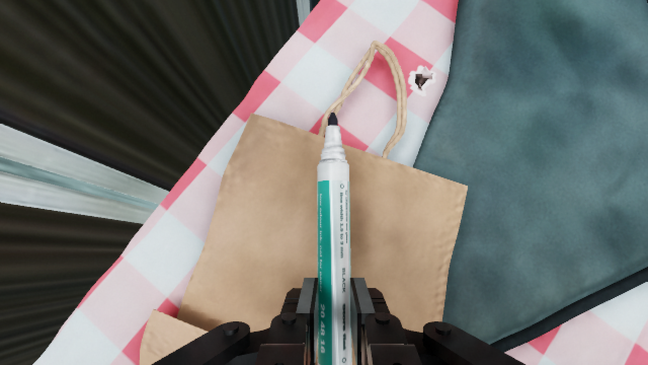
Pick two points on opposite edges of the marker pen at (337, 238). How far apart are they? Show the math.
Physical span ≈ 1.6 cm
Endpoints: (316, 239), (350, 238)
Span in the image = √((350 - 316)² + (239 - 238)²) = 34 px
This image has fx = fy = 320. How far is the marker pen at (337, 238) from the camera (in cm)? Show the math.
Distance = focal length × physical span / span in the image = 320 × 1.6 / 34 = 15.1 cm
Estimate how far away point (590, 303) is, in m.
0.195
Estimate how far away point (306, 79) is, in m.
0.240
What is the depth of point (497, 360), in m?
0.087
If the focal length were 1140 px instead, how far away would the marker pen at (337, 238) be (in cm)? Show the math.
Distance = focal length × physical span / span in the image = 1140 × 1.6 / 34 = 53.6 cm
